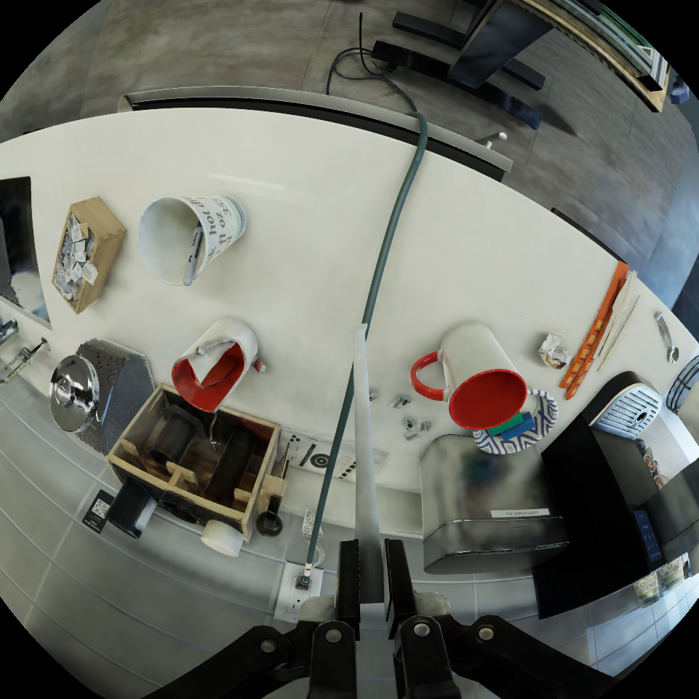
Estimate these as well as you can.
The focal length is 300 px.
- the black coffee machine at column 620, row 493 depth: 0.276 meters
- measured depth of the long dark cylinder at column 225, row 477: 0.424 meters
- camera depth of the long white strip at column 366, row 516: 0.112 meters
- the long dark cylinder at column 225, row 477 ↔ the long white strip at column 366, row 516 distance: 0.401 meters
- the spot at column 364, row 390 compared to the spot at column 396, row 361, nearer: The spot at column 364, row 390
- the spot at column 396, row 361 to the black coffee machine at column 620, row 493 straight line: 0.423 meters
